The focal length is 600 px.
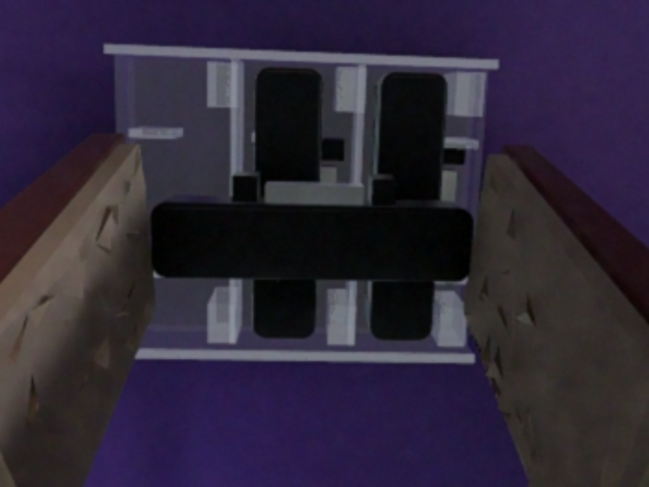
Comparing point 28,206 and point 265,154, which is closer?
point 28,206

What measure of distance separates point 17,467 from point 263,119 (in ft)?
0.174

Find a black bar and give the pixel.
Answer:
(429, 230)

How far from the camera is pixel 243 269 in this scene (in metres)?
0.073

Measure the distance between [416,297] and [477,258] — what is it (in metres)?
0.019

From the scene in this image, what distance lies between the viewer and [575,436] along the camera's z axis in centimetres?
4.6

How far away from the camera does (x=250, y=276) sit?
7.3cm

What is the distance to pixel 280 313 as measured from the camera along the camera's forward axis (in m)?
0.088

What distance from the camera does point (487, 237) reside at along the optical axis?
0.222 ft

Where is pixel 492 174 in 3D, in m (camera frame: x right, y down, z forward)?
(0.019, -0.008, 0.066)

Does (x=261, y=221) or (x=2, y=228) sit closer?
(x=2, y=228)

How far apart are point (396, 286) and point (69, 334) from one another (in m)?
0.050

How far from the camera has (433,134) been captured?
83mm

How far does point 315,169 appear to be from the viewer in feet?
0.273

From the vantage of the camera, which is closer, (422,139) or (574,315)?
(574,315)

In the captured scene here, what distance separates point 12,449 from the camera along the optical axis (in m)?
0.040

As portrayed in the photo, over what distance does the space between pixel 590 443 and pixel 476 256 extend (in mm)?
31

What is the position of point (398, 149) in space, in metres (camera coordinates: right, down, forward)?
(0.010, -0.013, 0.083)
